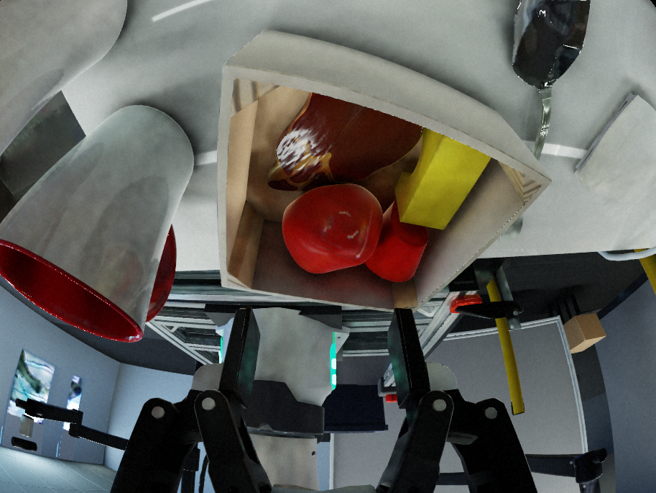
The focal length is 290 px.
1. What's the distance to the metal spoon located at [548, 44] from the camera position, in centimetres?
9.1
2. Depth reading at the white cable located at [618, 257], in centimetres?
22.1
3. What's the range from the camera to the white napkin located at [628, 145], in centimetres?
11.7
